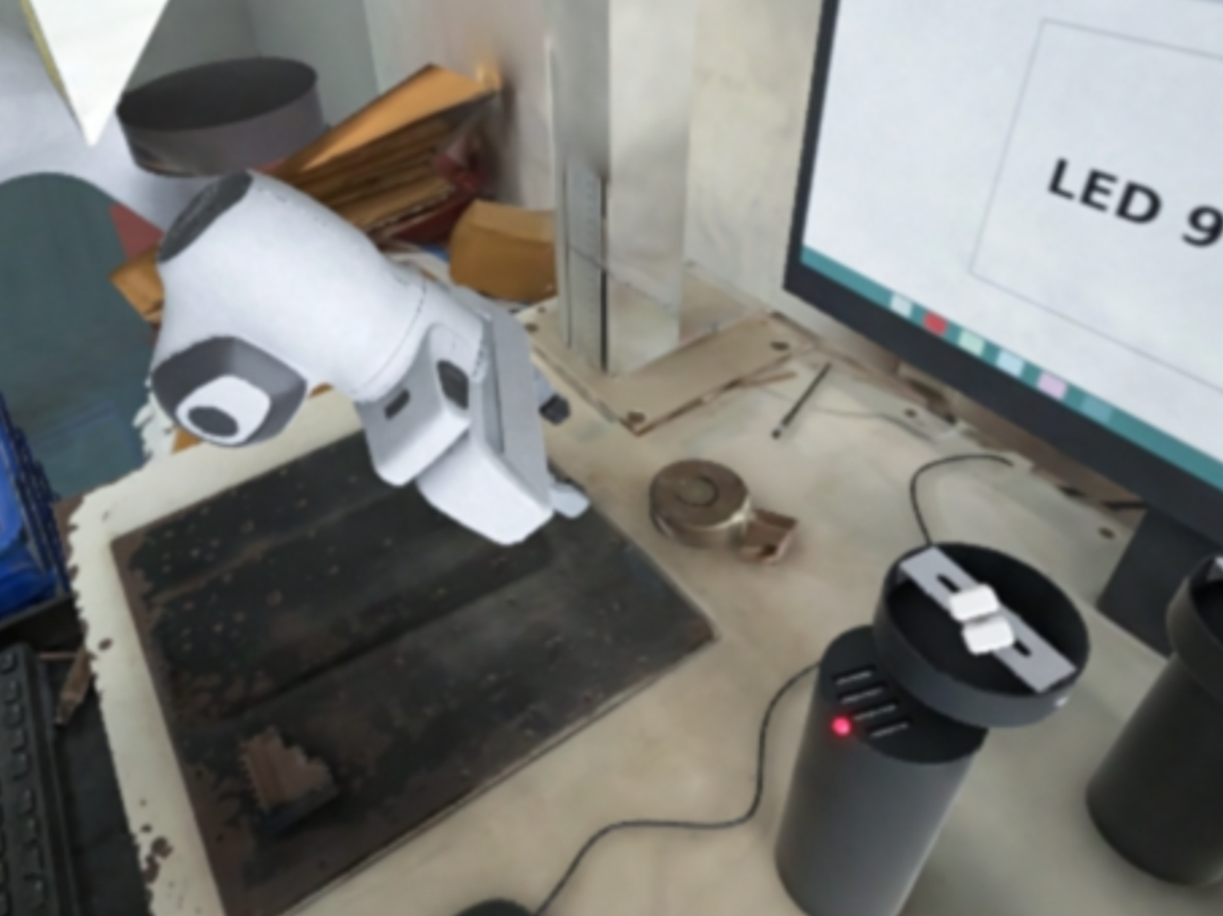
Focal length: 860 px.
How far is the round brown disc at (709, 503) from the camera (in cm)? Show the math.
Actual size: about 6.8 cm
Edges: (649, 503), (748, 503)
Size in pixels = 748 - 649 = 99 px
Distance = focal length * actual size / size in pixels = 860 * 6.8 / 99 = 59.1 cm
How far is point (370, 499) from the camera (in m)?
0.652
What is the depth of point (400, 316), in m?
0.492
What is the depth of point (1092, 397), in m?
0.454
